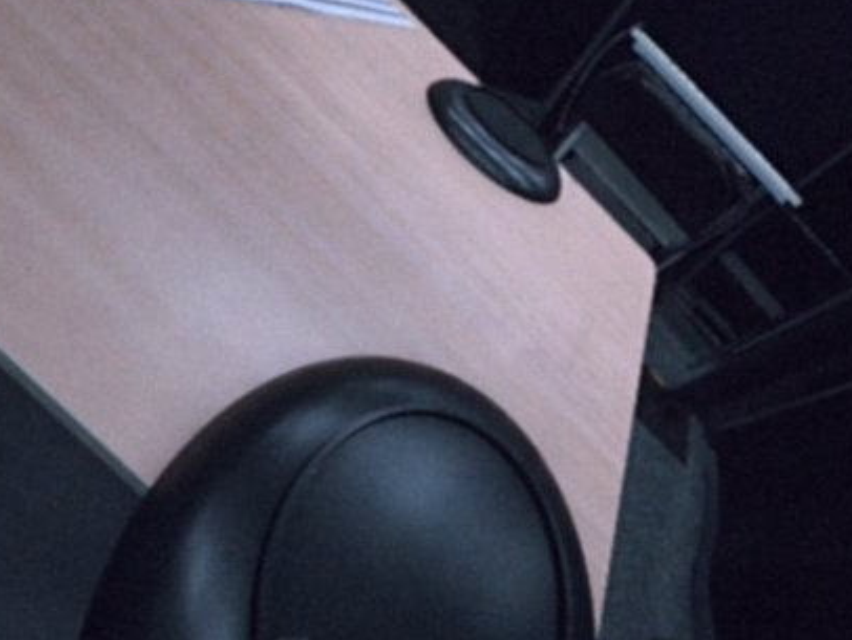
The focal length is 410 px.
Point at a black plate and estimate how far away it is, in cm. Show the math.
Position in the image: (456, 114)
Edge pixels: (438, 79), (558, 199)
Size in the image = √((558 − 438)² + (199 − 79)²) = 170 px
Physical size ≈ 19.8 cm
Distance = focal length × physical size / size in the image = 410 × 19.8 / 170 = 47.8 cm
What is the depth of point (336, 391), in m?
0.181
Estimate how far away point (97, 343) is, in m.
0.156
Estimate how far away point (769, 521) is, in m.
1.014
